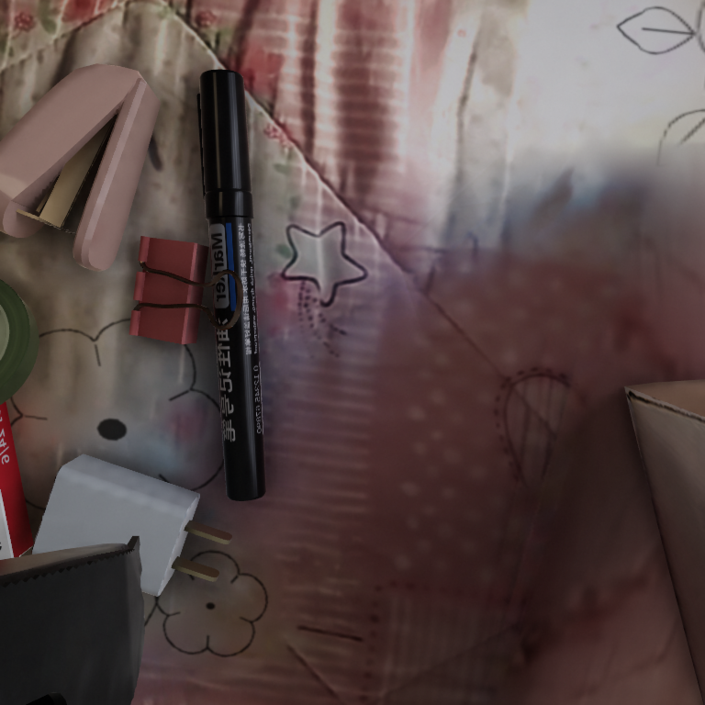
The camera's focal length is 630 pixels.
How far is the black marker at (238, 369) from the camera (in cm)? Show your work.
True size ≈ 9.1 cm
Edges: (229, 216), (246, 501)
Size in pixels = √((246 − 229)² + (501 − 216)²) = 286 px
Depth = focal length × true size / size in pixels = 630 × 9.1 / 286 = 20.0 cm
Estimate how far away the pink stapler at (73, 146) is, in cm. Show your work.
True size ≈ 5.0 cm
Edges: (51, 225), (97, 63)
Size in pixels = √((97 − 51)² + (225 − 63)²) = 168 px
Depth = focal length × true size / size in pixels = 630 × 5.0 / 168 = 18.8 cm
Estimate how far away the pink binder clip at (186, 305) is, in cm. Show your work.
True size ≈ 3.2 cm
Edges: (182, 344), (195, 243)
Size in pixels = √((195 − 182)² + (344 − 243)²) = 102 px
Depth = focal length × true size / size in pixels = 630 × 3.2 / 102 = 19.8 cm
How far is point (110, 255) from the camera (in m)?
0.203
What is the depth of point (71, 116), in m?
0.185
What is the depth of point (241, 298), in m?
0.191
